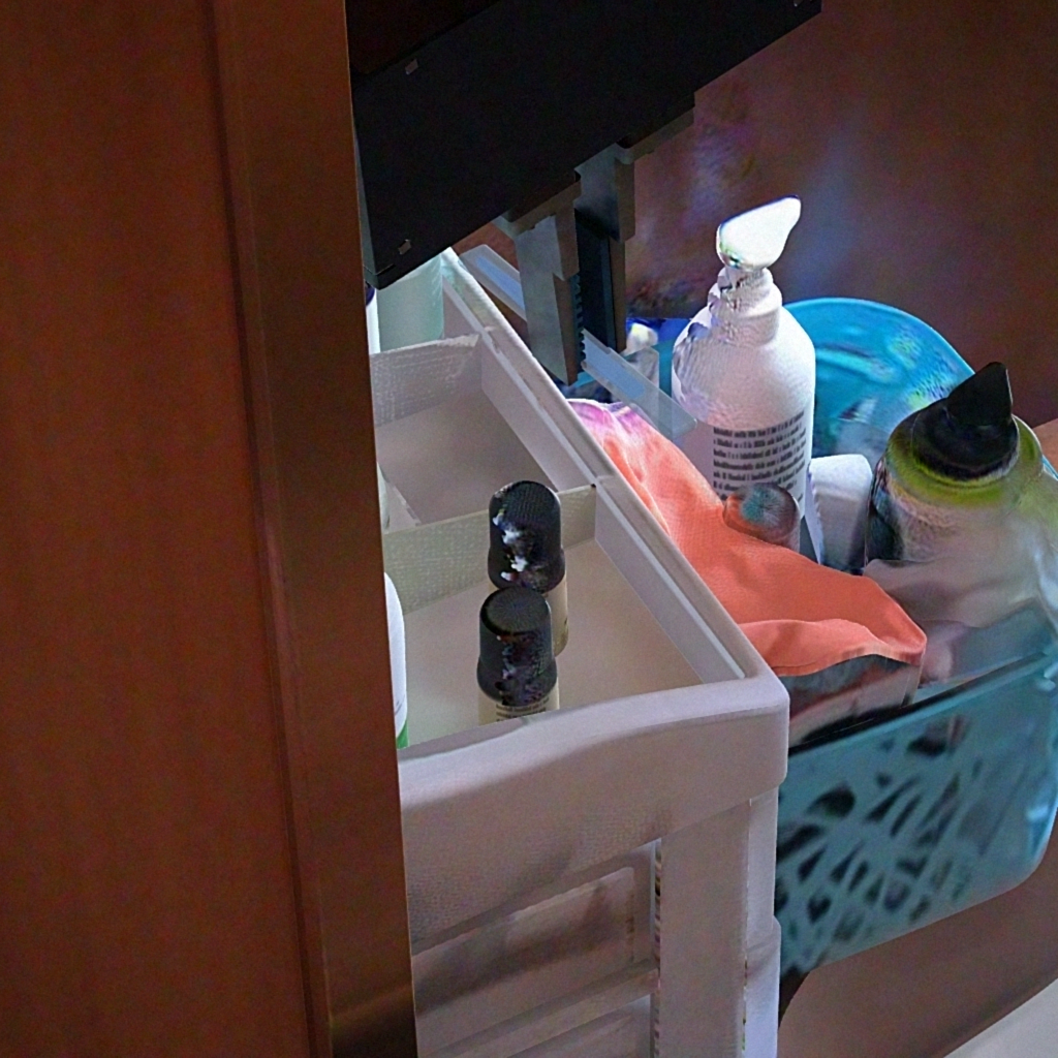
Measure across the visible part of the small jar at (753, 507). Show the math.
Real size ≈ 2.6 cm
Edge pixels: (727, 498), (799, 523)
Apparent size = √((799 − 727)² + (523 − 498)²) = 76 px
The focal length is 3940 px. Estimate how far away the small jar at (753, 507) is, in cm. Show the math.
Depth = focal length × real size / apparent size = 3940 × 2.6 / 76 = 134.8 cm
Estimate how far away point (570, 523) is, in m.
1.200
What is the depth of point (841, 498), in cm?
139.7
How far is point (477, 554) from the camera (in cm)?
118.8
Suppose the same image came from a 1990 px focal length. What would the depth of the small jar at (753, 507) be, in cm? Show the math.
Depth = focal length × real size / apparent size = 1990 × 2.6 / 76 = 68.1 cm
